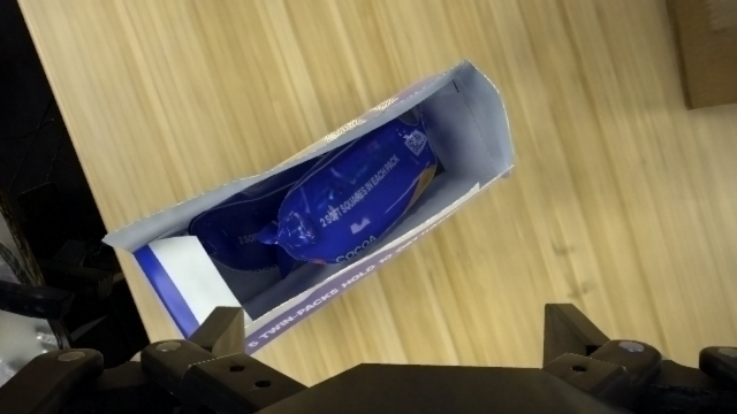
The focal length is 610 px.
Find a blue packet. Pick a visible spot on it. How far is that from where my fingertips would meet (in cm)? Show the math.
Where the fingertips would meet: at (390, 324), depth ~ 19.1 cm
Blue packet: at (352, 219), depth ~ 34.4 cm
Forward = object depth - fingertip depth = 34.4 - 19.1 = 15.3 cm
Right of the fingertips ~ -1.6 cm
Down from the fingertips ~ -3.0 cm
Straight-line distance = sqrt(forward**2 + right**2 + down**2) = sqrt(15.3**2 + (-1.6)**2 + (-3.0)**2) = 15.7 cm
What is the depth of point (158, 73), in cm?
41.5
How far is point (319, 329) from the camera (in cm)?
43.8
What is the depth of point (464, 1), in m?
0.432
